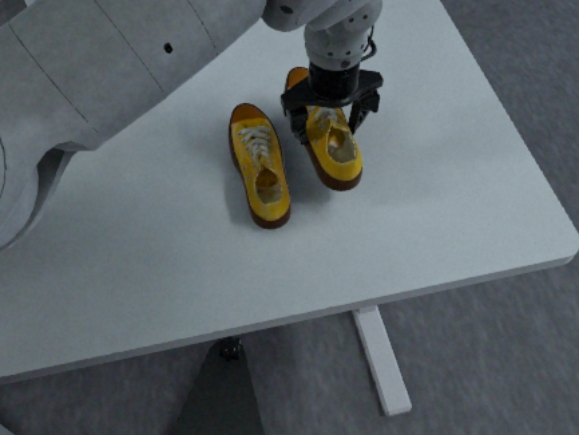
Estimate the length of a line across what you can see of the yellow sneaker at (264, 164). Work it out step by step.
True size ≈ 7.6 cm
Endpoints: (238, 171), (284, 159)
Size in the image = √((284 - 238)² + (171 - 159)²) = 48 px
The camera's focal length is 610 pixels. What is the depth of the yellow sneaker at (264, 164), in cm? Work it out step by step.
Distance = focal length × true size / size in the image = 610 × 7.6 / 48 = 96.6 cm
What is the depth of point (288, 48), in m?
1.162
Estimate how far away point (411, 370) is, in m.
1.597
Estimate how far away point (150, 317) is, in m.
0.846
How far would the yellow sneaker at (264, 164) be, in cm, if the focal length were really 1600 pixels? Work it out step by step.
Distance = focal length × true size / size in the image = 1600 × 7.6 / 48 = 253.3 cm
